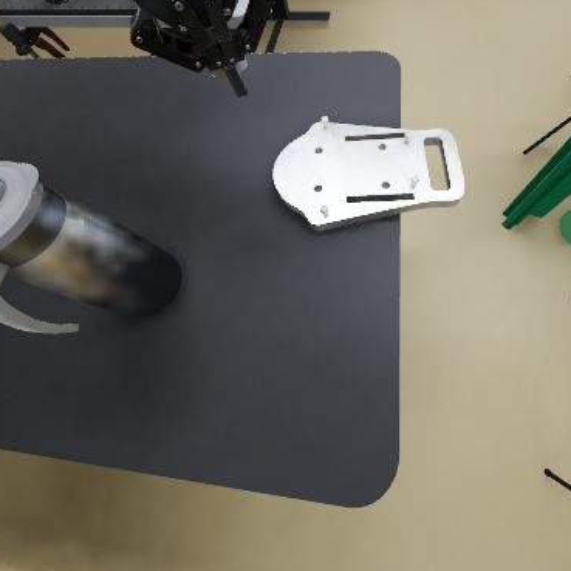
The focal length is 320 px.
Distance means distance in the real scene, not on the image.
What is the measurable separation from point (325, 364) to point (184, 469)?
18.9 centimetres

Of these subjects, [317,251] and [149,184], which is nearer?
[317,251]

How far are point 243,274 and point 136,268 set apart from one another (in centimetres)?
13.4

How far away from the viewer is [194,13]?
22.7 centimetres

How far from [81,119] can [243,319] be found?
1.741 ft

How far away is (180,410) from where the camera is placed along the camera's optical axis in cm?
44.9

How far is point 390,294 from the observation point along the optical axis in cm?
41.9

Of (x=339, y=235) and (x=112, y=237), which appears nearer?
(x=112, y=237)

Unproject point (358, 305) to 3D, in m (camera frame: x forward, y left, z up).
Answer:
(0.426, -0.100, -0.019)

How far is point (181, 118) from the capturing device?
0.58 meters

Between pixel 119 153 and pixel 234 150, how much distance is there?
0.21m

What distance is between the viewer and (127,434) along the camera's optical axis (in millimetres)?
457

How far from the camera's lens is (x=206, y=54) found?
26.1 cm

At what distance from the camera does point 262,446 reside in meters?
0.42

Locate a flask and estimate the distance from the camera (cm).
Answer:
(75, 239), 32.1 cm

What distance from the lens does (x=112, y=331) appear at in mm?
497

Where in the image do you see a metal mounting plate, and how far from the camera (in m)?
(347, 191), 0.446 m

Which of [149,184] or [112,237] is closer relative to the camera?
[112,237]

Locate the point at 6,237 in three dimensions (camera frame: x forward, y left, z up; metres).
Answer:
(0.271, 0.204, 0.043)
